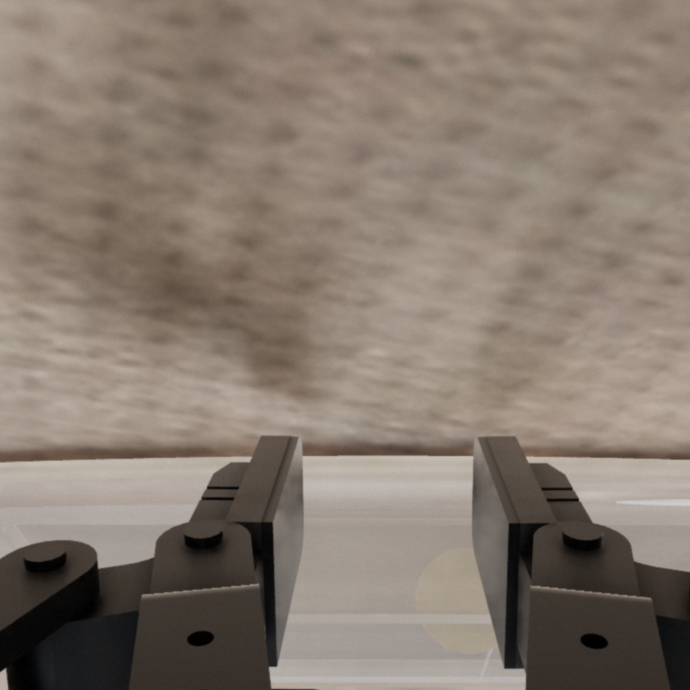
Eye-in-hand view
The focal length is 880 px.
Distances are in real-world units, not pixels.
| distance from point (x=216, y=407) to point (x=642, y=40) | 11.0 cm |
| distance from point (x=366, y=195) to point (x=99, y=572) | 6.4 cm |
| distance from point (x=84, y=366) to point (x=8, y=669) | 7.2 cm |
| point (x=84, y=366) vs point (x=8, y=669) closest | Point (x=8, y=669) |
| farther one between point (x=216, y=407) and point (x=99, y=572) | Point (x=216, y=407) |
| depth at point (x=642, y=40) | 10.8 cm |
